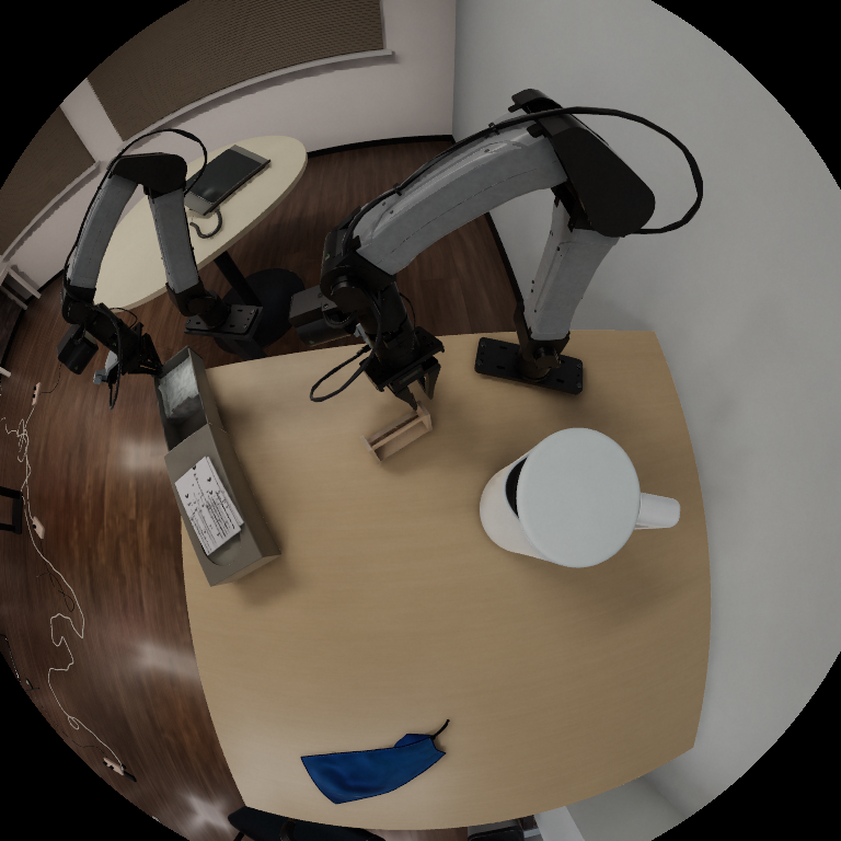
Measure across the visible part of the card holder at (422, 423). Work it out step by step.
Physical size: about 10.3 cm
Opposite edges: (368, 451), (428, 412)
Size in the image = sqrt((428 - 368)^2 + (451 - 412)^2) = 72 px
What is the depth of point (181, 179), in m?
0.31
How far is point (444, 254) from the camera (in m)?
1.61
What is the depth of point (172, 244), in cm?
39.5
